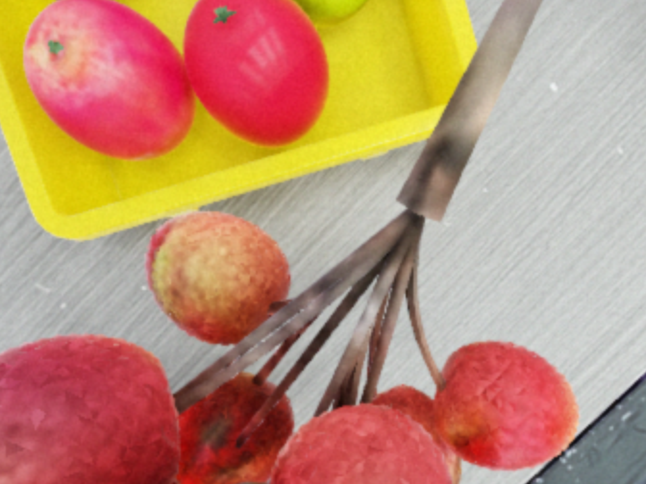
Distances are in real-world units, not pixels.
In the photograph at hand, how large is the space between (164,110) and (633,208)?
0.30m

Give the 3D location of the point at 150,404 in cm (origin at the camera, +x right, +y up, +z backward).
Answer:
(-3.0, -3.0, -7.6)

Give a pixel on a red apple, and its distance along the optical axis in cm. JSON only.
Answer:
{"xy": [106, 50], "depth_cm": 24.2}

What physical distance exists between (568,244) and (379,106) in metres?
0.16

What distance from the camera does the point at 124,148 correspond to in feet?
0.88

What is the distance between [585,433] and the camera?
26.1cm

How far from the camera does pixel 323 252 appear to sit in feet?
0.97

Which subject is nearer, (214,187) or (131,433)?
(131,433)

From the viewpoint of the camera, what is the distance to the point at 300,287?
296 mm

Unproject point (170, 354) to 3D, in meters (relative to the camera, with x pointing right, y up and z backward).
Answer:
(-0.102, -0.082, -0.301)

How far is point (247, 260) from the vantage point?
0.380ft

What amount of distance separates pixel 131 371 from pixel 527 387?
3.48 inches

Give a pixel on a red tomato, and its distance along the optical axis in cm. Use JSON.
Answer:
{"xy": [262, 87], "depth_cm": 24.1}

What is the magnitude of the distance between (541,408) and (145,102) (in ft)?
0.79

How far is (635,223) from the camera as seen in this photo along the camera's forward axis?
0.28 meters

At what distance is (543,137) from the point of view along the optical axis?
0.950ft

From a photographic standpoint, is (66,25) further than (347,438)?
Yes

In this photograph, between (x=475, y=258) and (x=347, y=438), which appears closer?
(x=347, y=438)

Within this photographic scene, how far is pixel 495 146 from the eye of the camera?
293 mm
